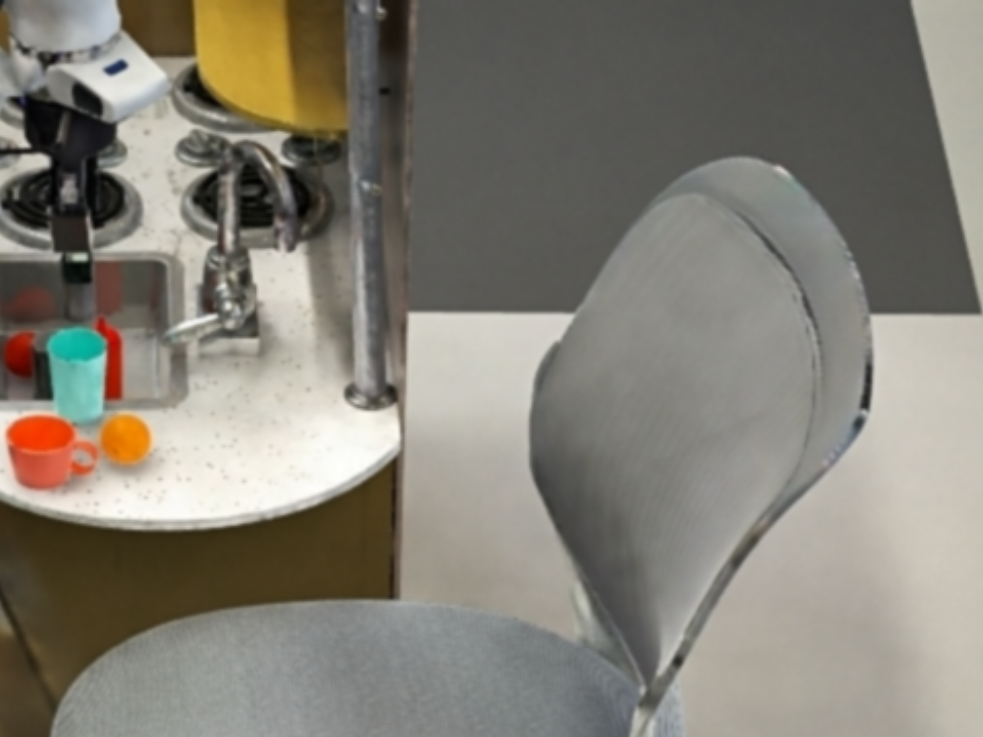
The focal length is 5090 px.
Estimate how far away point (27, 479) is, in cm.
408.0
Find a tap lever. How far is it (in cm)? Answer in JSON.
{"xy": [183, 331], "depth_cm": 422.6}
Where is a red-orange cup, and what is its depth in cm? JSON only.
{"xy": [44, 454], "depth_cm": 405.9}
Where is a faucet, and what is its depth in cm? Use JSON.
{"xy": [276, 171], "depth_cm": 414.0}
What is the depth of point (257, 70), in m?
4.155
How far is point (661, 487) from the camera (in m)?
3.834
